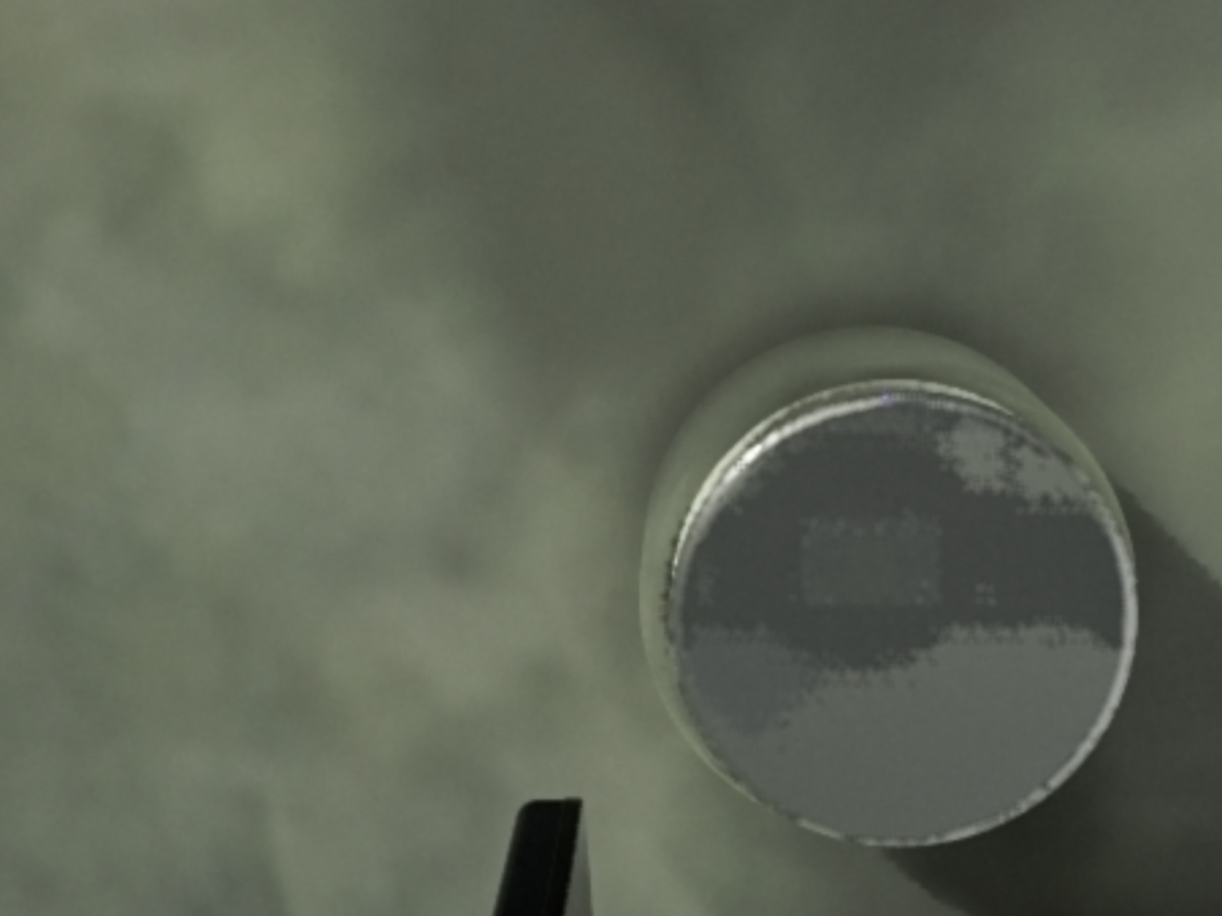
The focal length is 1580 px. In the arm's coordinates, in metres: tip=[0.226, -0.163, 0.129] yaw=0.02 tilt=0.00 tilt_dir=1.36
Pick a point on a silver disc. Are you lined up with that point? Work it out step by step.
Silver disc: at (968, 684)
Going straight down, the gripper lands at: (933, 658)
Offset right in the image ≈ 0.004 m
Offset up in the image ≈ -0.003 m
Image right, in the arm's axes = (cos(yaw), sin(yaw)) = (cos(0.02), sin(0.02)) = (1.000, 0.020)
Image up, in the arm's axes = (-sin(yaw), cos(yaw)) = (-0.020, 1.000)
Move = offset right · image right + offset up · image up = 0.004 · (1.000, 0.020) + (-0.003) · (-0.020, 1.000) = (0.004, -0.003) m
Goal = tip + move = (0.226, -0.163) + (0.004, -0.003) = (0.230, -0.166) m
Length of the move = √(0.004² + (-0.003)²) = 0.005 m
Lined up (within 0.02 m)? 0.005 < 0.02, so yes
